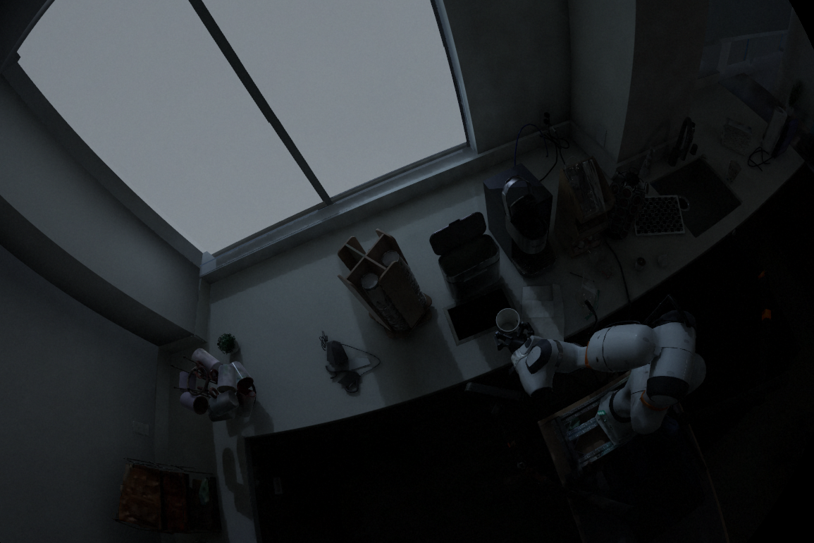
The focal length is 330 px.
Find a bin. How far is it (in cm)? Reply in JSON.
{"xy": [471, 269], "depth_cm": 122.3}
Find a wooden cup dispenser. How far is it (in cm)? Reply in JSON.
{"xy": [368, 261], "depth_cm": 111.9}
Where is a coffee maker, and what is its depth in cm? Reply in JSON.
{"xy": [516, 189], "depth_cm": 121.7}
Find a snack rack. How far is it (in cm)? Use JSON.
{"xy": [140, 498], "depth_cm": 85.6}
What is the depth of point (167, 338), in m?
1.684
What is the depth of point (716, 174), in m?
1.154
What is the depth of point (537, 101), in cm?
150.2
